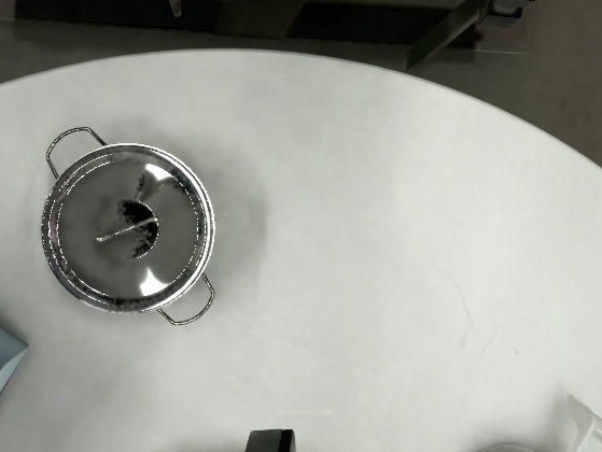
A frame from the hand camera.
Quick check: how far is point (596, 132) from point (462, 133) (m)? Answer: Around 0.85 metres
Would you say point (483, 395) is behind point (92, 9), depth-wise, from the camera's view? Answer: Nope
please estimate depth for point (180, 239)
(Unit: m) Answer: Around 0.58 metres
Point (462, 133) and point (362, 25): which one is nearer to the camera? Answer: Point (462, 133)
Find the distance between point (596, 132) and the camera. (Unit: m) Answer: Around 1.45 metres
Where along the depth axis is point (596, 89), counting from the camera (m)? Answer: Around 1.45 metres
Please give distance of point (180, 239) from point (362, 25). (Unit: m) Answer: Around 0.82 metres
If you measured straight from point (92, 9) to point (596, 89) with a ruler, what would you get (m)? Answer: Around 0.73 metres
